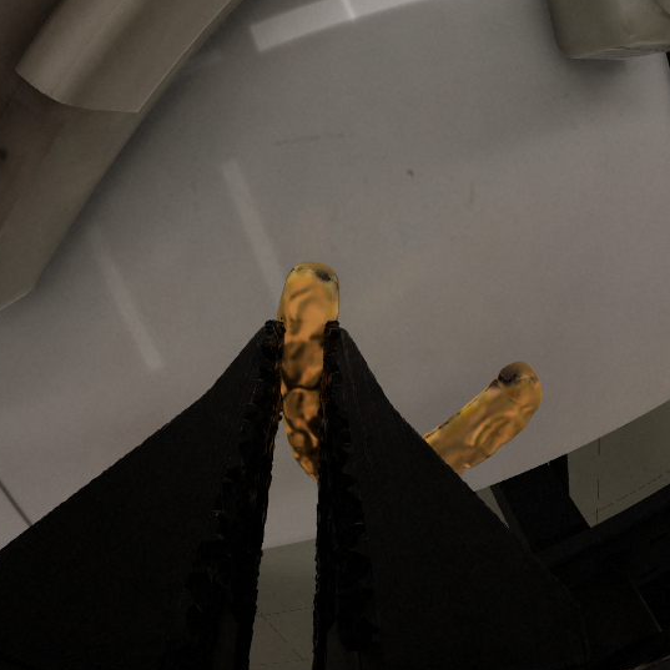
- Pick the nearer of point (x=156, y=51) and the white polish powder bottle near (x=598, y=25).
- point (x=156, y=51)
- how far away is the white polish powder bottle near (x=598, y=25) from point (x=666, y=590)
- 31.5in
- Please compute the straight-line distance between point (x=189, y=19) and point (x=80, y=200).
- 3.4in
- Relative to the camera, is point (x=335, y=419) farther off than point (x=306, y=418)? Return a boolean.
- false
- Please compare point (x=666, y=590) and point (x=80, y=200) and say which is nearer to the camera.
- point (x=80, y=200)
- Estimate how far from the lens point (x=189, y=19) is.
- 3.2in
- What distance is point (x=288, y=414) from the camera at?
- 4.1in
